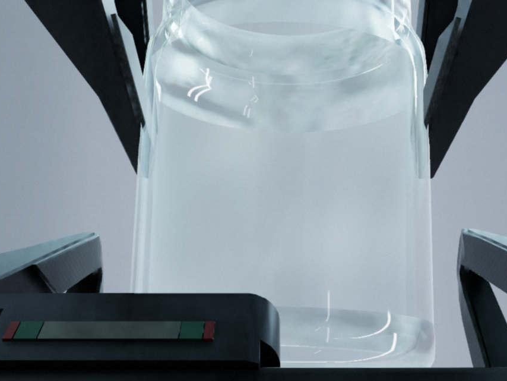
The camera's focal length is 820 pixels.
Teleop check — nudging the hand 4 cm forward, would it still be short of the point at [145, 3]? No
Does the point at [145, 3] appear on the right-hand side relative to the gripper? No
